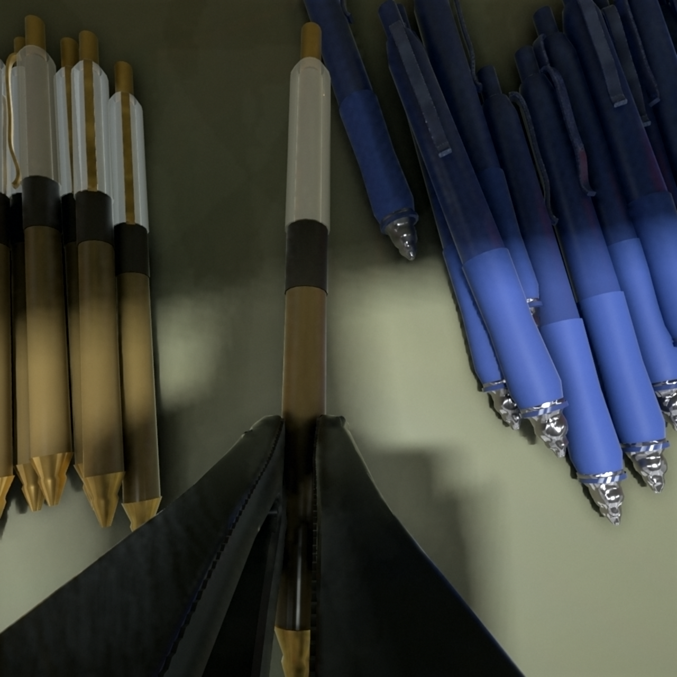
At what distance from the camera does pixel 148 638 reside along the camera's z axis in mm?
32

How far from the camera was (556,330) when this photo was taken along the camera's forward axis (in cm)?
12.1

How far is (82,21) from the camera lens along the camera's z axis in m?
0.15

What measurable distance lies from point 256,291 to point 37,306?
2.23 inches

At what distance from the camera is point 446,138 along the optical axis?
0.400 feet

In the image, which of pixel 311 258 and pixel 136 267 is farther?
pixel 136 267

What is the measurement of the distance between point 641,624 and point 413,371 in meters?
0.09

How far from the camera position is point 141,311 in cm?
12.1

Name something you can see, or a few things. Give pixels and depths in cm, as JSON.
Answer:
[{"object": "gold tipped pen", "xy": [48, 248], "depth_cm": 11.8}, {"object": "blue pen", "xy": [655, 238], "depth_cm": 12.3}]

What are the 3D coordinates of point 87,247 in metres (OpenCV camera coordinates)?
(-0.067, -0.024, 0.117)

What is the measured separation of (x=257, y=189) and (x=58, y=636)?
12.7 cm

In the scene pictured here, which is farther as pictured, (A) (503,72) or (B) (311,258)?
(A) (503,72)

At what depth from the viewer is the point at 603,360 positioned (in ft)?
0.40

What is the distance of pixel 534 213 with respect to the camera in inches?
5.04

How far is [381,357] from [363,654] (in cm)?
10.0

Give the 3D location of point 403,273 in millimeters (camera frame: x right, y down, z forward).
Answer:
(20, -20, 134)

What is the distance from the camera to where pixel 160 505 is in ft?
0.39

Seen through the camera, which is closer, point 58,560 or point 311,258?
point 311,258
